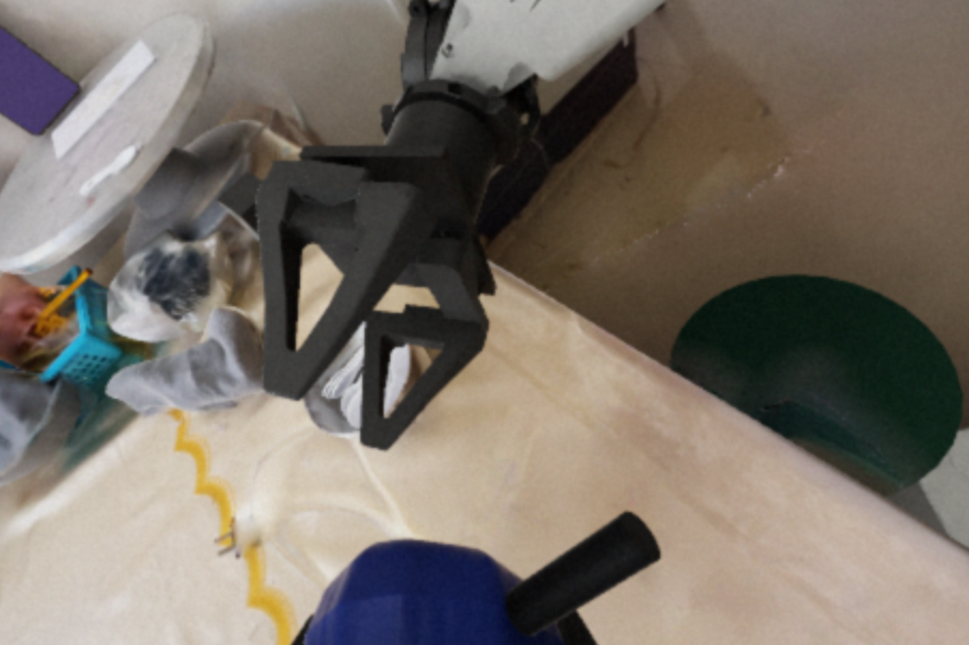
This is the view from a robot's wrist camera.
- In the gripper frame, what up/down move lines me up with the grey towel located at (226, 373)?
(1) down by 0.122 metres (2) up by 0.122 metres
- (1)
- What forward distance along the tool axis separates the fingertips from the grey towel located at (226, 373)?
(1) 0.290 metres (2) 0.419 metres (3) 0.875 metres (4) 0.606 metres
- (1)
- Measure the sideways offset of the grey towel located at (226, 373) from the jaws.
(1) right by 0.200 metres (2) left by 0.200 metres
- (2)
